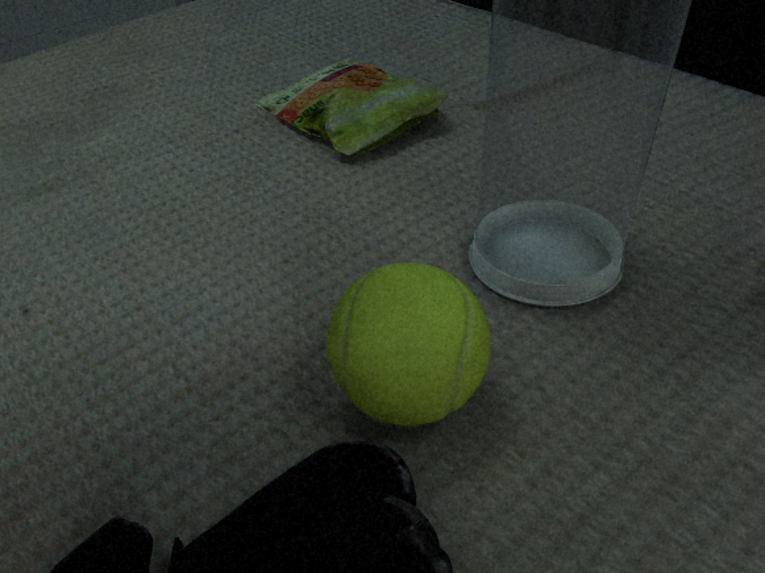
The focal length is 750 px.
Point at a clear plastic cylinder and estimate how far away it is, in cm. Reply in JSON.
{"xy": [554, 153], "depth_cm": 30.8}
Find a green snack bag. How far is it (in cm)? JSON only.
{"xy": [375, 99], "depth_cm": 48.9}
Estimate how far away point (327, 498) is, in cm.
25.0
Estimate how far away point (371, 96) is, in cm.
49.1
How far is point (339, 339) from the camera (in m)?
0.286
